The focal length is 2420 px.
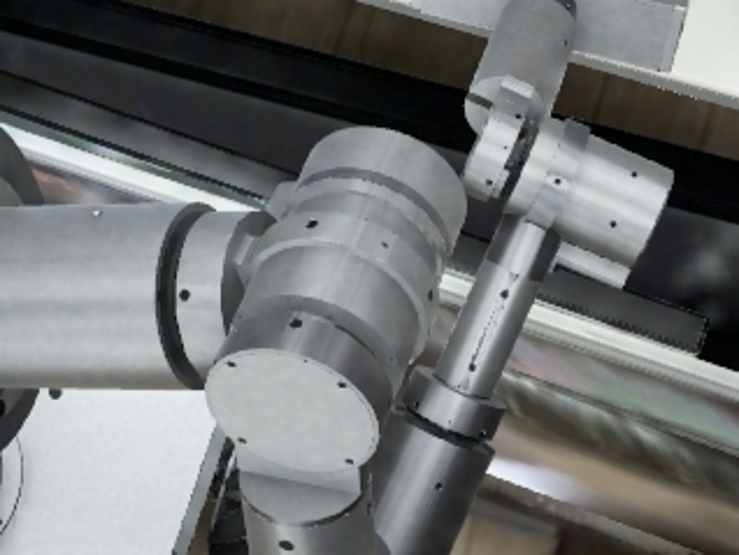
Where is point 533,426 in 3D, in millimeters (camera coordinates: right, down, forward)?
(151, 137, 2237)

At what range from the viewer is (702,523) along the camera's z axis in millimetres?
2355

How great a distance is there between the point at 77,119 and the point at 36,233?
109.3 cm

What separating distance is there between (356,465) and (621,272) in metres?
0.277

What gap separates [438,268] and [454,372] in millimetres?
193

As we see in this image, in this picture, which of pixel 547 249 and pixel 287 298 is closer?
pixel 287 298

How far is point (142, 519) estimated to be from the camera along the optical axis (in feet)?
7.240

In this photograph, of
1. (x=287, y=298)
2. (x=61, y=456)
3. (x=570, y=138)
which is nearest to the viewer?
(x=287, y=298)

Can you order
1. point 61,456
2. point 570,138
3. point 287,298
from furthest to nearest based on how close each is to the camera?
1. point 61,456
2. point 570,138
3. point 287,298

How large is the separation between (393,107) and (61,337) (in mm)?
1054

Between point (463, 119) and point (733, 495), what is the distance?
44.5 centimetres

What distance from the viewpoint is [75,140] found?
2143mm

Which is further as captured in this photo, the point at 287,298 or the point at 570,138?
the point at 570,138

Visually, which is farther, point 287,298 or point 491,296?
point 491,296

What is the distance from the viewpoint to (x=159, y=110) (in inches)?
86.97

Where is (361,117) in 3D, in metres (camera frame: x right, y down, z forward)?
(-0.007, -0.137, 2.063)

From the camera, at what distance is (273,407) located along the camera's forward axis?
38.42 inches

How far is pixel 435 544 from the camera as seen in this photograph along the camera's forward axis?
121.7cm

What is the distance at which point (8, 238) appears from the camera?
1050 mm

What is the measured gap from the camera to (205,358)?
101.7cm

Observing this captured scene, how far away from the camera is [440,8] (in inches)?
52.54

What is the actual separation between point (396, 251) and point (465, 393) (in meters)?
0.236

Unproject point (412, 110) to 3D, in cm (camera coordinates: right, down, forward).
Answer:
(3.7, -14.3, 206.2)
